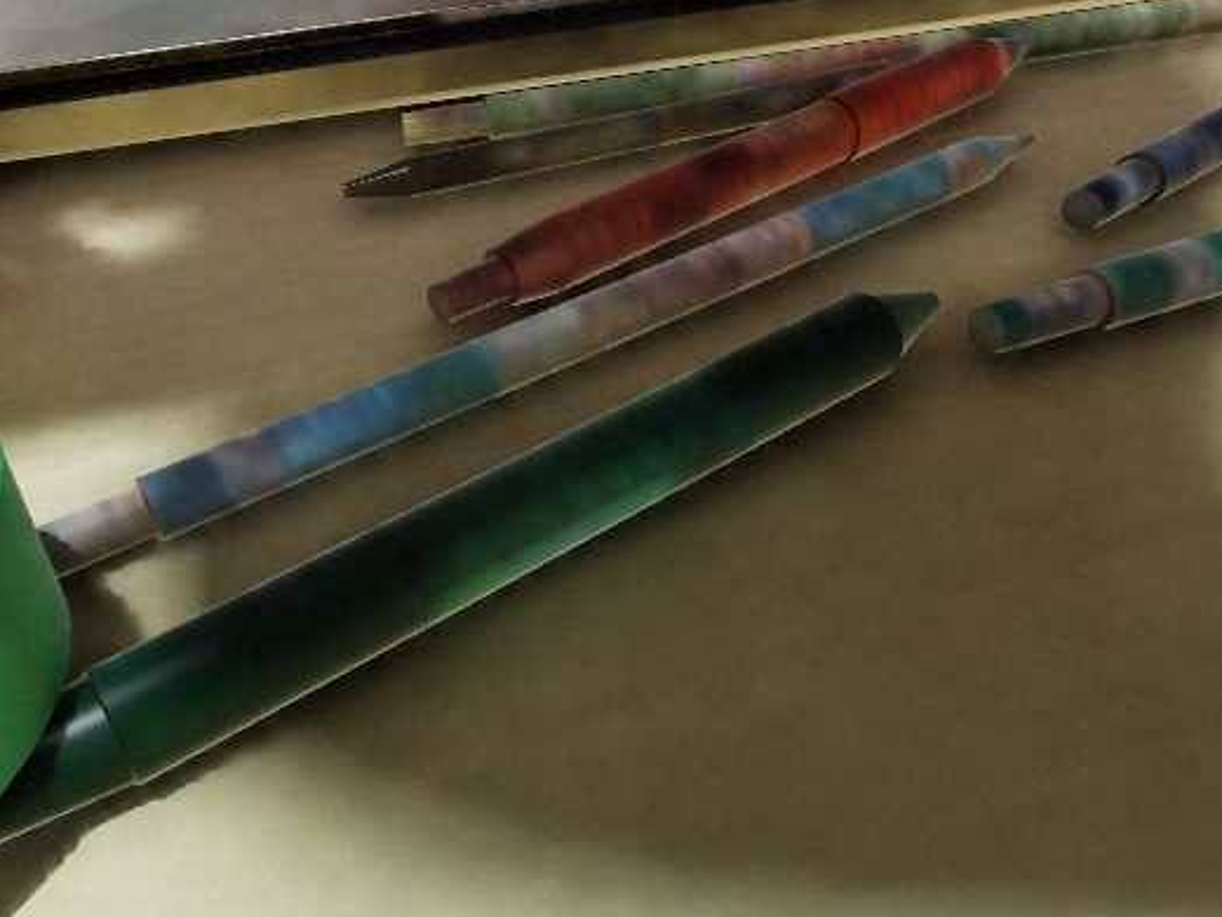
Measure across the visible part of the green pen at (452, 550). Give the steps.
Physical span ≈ 1.2 cm
Edge pixels: (425, 501), (479, 599)
Apparent span = √((479 - 425)² + (599 - 501)²) = 112 px
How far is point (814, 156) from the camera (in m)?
0.199
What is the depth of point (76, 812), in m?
0.105
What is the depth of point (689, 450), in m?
0.128
